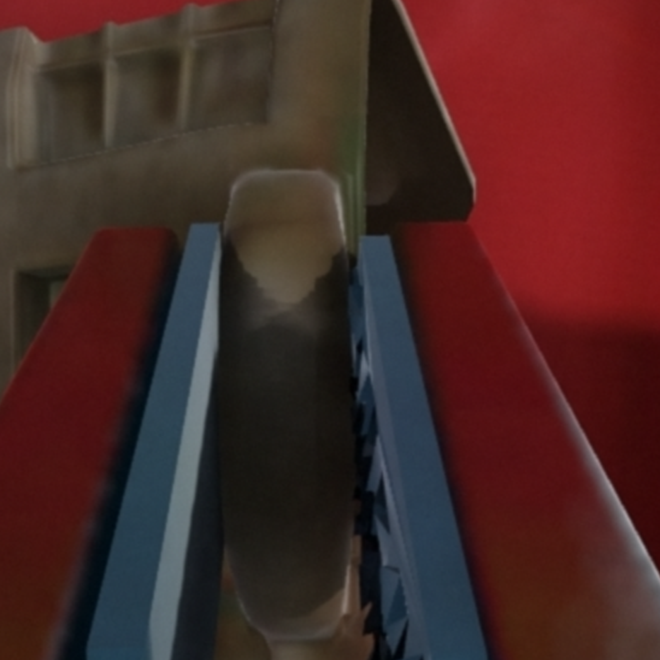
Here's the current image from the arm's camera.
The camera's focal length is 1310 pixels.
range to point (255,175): 9.8 cm
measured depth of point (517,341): 7.2 cm
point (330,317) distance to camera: 8.8 cm
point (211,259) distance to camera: 8.5 cm
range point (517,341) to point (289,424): 1.9 cm
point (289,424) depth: 8.5 cm
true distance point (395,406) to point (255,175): 3.7 cm
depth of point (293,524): 8.6 cm
